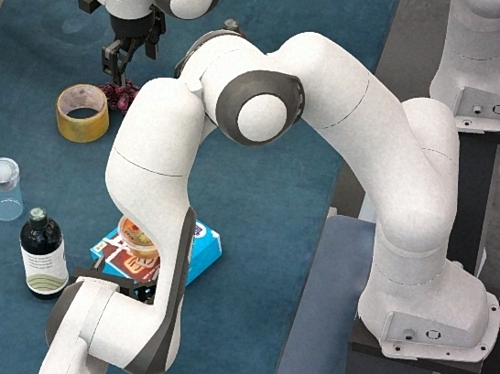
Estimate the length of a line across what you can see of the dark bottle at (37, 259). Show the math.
Physical size ≈ 6.5 cm
Edges: (23, 262), (64, 256)
Size in the image = √((64 - 23)² + (262 - 256)²) = 41 px
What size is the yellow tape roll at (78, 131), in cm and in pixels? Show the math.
Physical size ≈ 10.6 cm
Edges: (79, 84), (85, 142)
Size in the image = √((85 - 79)² + (142 - 84)²) = 58 px
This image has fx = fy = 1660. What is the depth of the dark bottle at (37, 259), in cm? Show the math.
Depth = focal length × physical size / size in the image = 1660 × 6.5 / 41 = 263.2 cm
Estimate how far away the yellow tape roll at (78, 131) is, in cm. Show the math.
Depth = focal length × physical size / size in the image = 1660 × 10.6 / 58 = 303.4 cm
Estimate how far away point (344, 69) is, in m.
2.23
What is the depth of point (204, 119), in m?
2.22
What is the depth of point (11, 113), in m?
2.96
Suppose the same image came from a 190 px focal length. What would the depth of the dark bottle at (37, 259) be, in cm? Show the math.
Depth = focal length × physical size / size in the image = 190 × 6.5 / 41 = 30.1 cm
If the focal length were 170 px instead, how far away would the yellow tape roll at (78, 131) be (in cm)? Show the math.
Depth = focal length × physical size / size in the image = 170 × 10.6 / 58 = 31.1 cm
